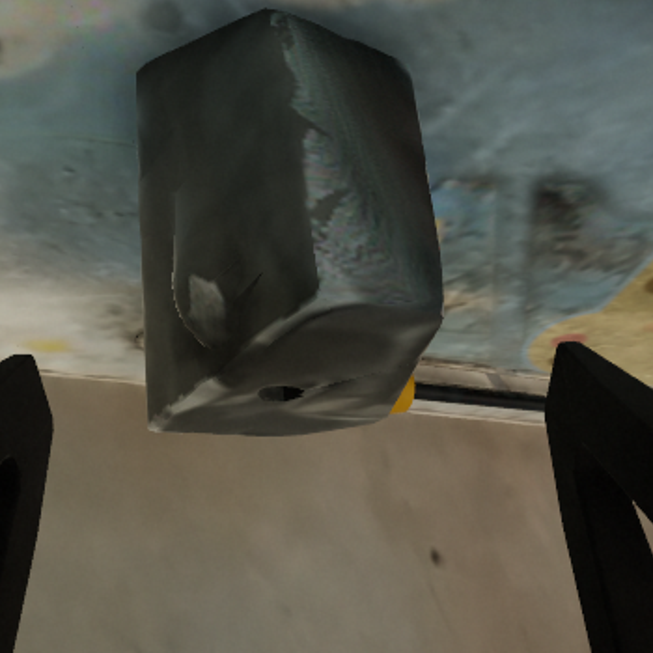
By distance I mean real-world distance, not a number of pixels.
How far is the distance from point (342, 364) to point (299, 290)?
0.078 feet

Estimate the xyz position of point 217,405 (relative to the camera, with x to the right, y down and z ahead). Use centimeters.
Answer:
(-2.1, 1.5, 16.0)

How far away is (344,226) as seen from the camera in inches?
5.06

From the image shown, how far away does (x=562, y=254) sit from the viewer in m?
0.24

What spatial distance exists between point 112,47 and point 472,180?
3.49 inches

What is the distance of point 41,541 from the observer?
0.29 m

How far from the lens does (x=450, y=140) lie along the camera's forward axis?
7.39 inches

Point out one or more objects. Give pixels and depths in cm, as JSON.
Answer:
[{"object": "grey faceted block", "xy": [278, 168], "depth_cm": 13.4}, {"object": "yellow screwdriver", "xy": [467, 394], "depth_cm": 31.7}]

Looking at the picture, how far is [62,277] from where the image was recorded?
23.7cm

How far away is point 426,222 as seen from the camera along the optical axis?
137 mm

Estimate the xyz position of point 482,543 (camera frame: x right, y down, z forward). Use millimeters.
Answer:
(66, 92, 355)

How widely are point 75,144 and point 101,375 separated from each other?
0.454 ft

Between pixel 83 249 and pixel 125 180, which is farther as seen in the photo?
pixel 83 249

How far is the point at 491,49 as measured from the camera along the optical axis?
0.533 feet

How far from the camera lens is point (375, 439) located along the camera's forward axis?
1.168 ft

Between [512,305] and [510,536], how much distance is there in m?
0.14
